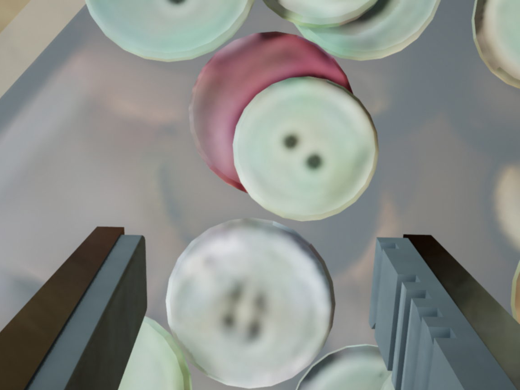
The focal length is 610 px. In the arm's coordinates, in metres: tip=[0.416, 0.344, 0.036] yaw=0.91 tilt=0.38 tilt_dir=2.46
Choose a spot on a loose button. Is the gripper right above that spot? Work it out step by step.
Loose button: at (273, 317)
Going straight down, the gripper lands at: (259, 273)
Offset right in the picture ≈ 0.003 m
Offset up in the picture ≈ -0.007 m
Picture right, in the arm's axes = (cos(yaw), sin(yaw)) = (cos(0.91), sin(0.91)) = (0.614, 0.790)
Picture up, in the arm's axes = (-sin(yaw), cos(yaw)) = (-0.790, 0.614)
Move = offset right × picture right + offset up × picture up = 0.003 × (0.614, 0.790) + (-0.007) × (-0.790, 0.614) = (0.007, -0.002) m
Goal = tip + move = (0.416, 0.344) + (0.007, -0.002) = (0.423, 0.342) m
Length of the move = √(0.007² + (-0.002)²) = 0.007 m
Lined up (within 0.02 m)? 0.007 < 0.02, so yes
